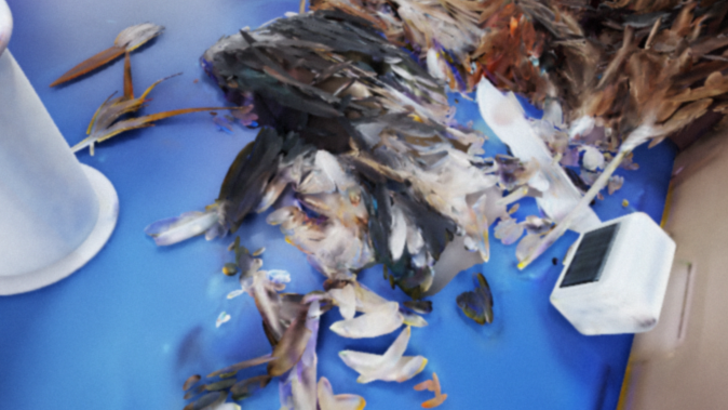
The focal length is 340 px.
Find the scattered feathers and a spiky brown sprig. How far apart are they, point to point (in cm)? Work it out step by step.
Scattered feathers: at (444, 205), depth ≈ 25.9 cm
Spiky brown sprig: at (97, 121), depth ≈ 24.5 cm
Gap in the image plane ≈ 26.3 cm
Depth gap = 25.9 - 24.5 = 1.4 cm
Distance = √(gap in the image plane² + depth gap²) = √(26.3² + 1.4²) = 26.3 cm
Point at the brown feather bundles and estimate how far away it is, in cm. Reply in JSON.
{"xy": [582, 71], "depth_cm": 36.1}
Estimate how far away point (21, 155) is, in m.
0.144
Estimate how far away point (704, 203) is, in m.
0.274
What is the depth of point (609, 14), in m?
0.419
